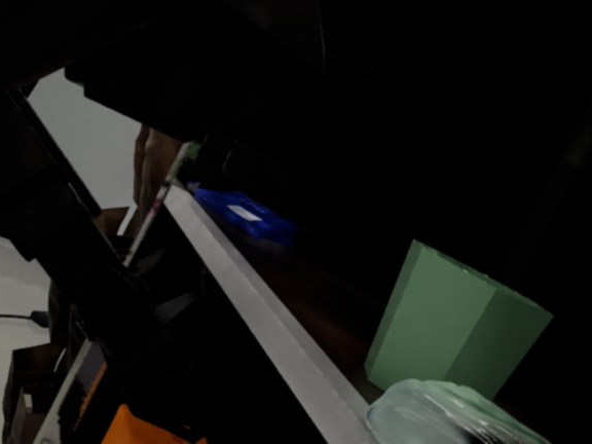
Looking at this photo, what's the depth of the blue wipes pack near (225, 202) in mm?
Answer: 868 mm
Out of point (19, 355) and point (555, 251), which is closer in?
Answer: point (555, 251)
Measure how far the blue wipes pack near (225, 202) and point (19, 355) are from each other. Report lengths in mm.
Answer: 448 mm
So how far is point (201, 197) from point (555, 251) in mm?
Answer: 405 mm
Is point (517, 266) nearer to the camera than point (182, 164), or the other way round?
Answer: point (182, 164)
Which is closest to the camera between point (3, 137) and point (528, 369)?
Answer: point (3, 137)
the depth at point (201, 197) in mm?
Answer: 870 mm
